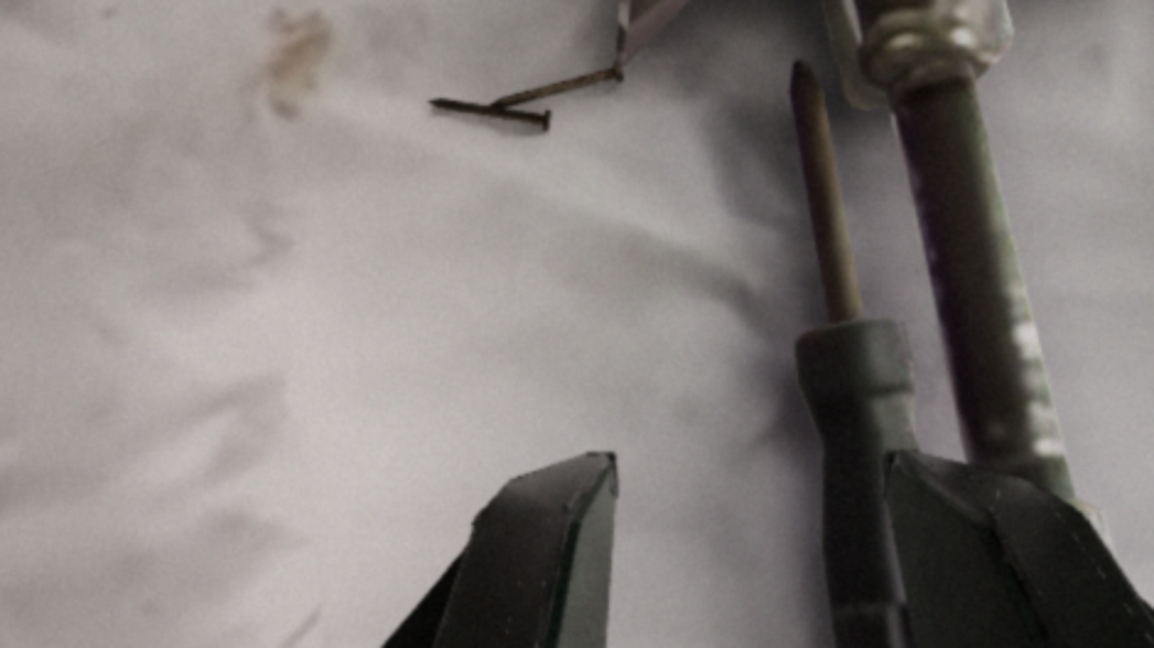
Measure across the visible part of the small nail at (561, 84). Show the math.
Physical span: about 2.4 cm
Edges: (498, 98), (623, 71)
Span in the image = sqrt((623 - 498)^2 + (98 - 71)^2) = 128 px
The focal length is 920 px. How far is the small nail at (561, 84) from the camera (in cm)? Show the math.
Distance from the camera = focal length * physical span / span in the image = 920 * 2.4 / 128 = 17.2 cm
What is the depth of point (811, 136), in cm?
16.2
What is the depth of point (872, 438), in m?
0.144
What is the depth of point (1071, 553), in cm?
6.7
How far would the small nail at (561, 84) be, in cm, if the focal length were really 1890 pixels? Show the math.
Distance from the camera = focal length * physical span / span in the image = 1890 * 2.4 / 128 = 35.4 cm
